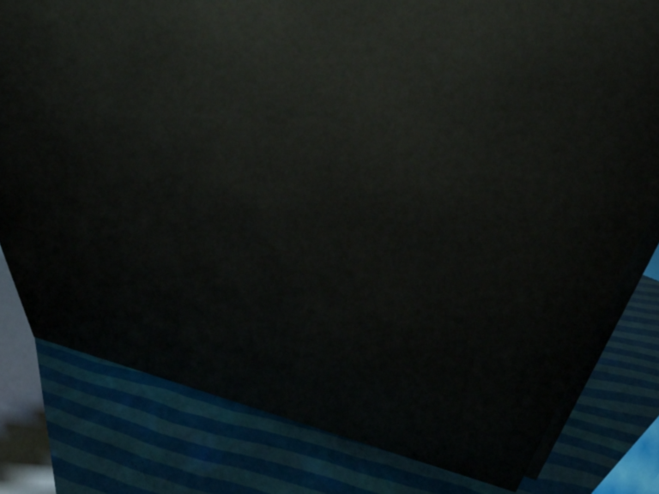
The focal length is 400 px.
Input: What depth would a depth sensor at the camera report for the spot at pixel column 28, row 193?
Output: The z-distance from the camera to the spot at pixel column 28, row 193 is 1.96 m.
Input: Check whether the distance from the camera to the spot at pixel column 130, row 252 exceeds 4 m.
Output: No
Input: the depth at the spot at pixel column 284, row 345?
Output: The camera sees the spot at pixel column 284, row 345 at a depth of 1.94 m.
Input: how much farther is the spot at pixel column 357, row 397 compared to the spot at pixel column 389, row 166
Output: The depth offset of the spot at pixel column 357, row 397 relative to the spot at pixel column 389, row 166 is 0.54 m.
